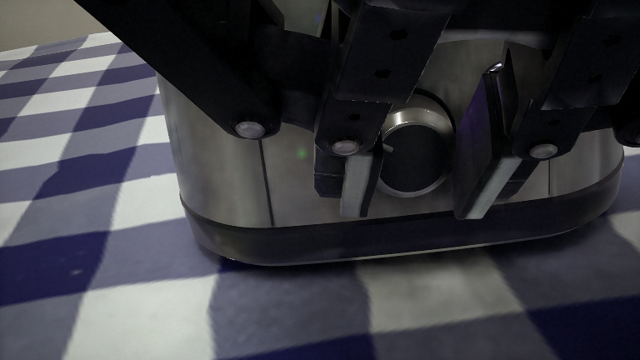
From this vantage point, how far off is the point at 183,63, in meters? I'd estimate 0.100 meters.
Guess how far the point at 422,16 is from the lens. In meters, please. Its depth is about 0.083 meters.
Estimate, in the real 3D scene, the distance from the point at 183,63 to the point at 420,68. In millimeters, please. They're about 37 millimeters apart.
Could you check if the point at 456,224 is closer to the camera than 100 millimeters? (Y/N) N
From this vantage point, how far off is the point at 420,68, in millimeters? The camera is 94 millimeters from the point at 420,68.
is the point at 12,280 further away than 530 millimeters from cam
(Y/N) N
